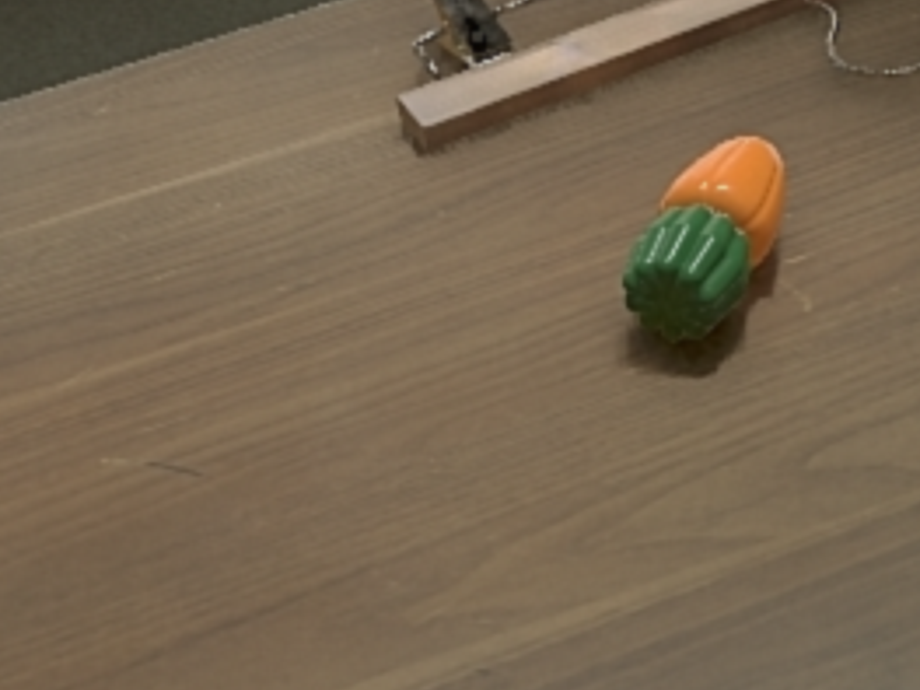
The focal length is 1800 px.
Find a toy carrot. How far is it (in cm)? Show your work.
Position in the image: (701, 288)
Endpoints: (661, 206), (754, 266)
Size in pixels = √((754 − 661)² + (266 − 206)²) = 111 px
Actual size ≈ 3.6 cm
Depth = focal length × actual size / size in pixels = 1800 × 3.6 / 111 = 58.4 cm
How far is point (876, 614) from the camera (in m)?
0.492
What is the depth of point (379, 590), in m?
0.536
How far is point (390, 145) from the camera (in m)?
0.736
